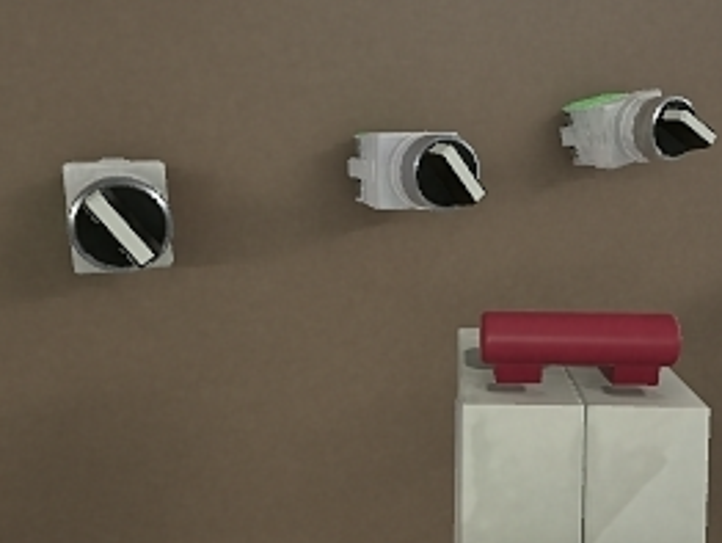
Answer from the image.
Please identify which of the spot at (103,70) and the white switch seen at (136,208) is nearest the camera. Answer: The white switch seen at (136,208) is closer to the camera.
Guess how far the spot at (508,219) is from the lens. No need to be exact. Answer: The camera is 31 cm from the spot at (508,219).
Of the spot at (48,106) and the spot at (387,62), which has the smaller depth? Answer: I'd say the spot at (48,106).
Is the spot at (48,464) or the spot at (626,224) the nearer one? Answer: I'd say the spot at (48,464).
Along the viewing direction, how far away is the spot at (42,84)? No need to be exact. Answer: It's about 23 cm away.
